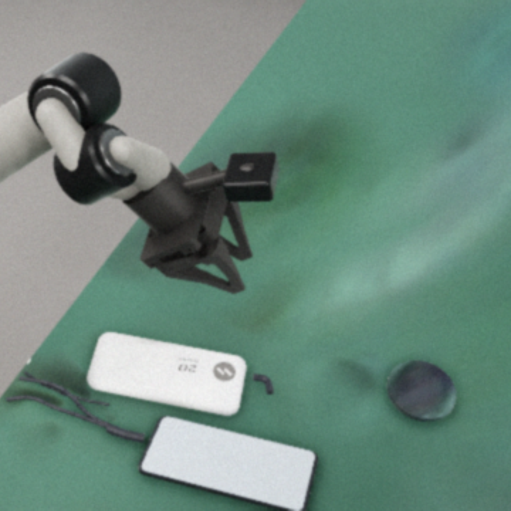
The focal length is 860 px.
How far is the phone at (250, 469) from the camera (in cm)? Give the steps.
Real span ≈ 16.5 cm
Edge pixels: (147, 443), (312, 485)
Span in the image = √((312 - 147)² + (485 - 443)²) = 170 px
Depth = focal length · real span / span in the image = 860 · 16.5 / 170 = 83.5 cm
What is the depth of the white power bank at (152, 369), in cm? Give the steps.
Real span ≈ 16.1 cm
Edge pixels: (92, 358), (242, 387)
Span in the image = √((242 - 92)² + (387 - 358)²) = 153 px
Depth = focal length · real span / span in the image = 860 · 16.1 / 153 = 90.5 cm
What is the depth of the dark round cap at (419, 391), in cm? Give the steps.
Real span ≈ 7.1 cm
Edge pixels: (387, 391), (455, 391)
Span in the image = 455 - 387 = 68 px
Depth = focal length · real span / span in the image = 860 · 7.1 / 68 = 89.8 cm
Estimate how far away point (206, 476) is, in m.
0.840
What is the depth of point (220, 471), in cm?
84.3
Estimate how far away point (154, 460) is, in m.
0.851
